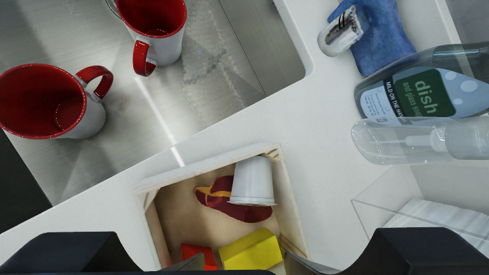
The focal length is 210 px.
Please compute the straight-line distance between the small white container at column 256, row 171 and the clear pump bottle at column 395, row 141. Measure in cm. 17 cm
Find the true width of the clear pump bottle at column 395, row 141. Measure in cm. 6 cm
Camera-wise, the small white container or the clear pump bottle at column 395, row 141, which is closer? the small white container
